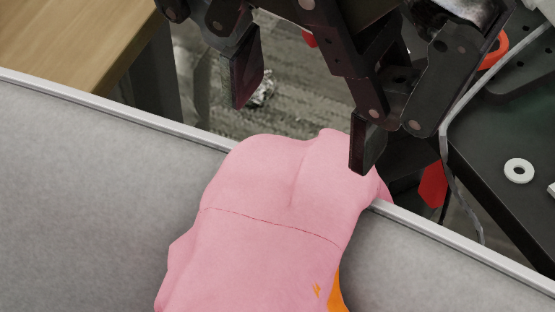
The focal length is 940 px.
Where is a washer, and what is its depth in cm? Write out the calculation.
Position in the image: (510, 165)
Endpoints: (504, 170), (534, 170)
Span in pixels = 534 - 504 = 30 px
Real span ≈ 1.9 cm
Depth = focal length * real span / span in pixels = 940 * 1.9 / 30 = 59.5 cm
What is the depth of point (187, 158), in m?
0.46
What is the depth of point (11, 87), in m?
0.49
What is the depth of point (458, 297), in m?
0.41
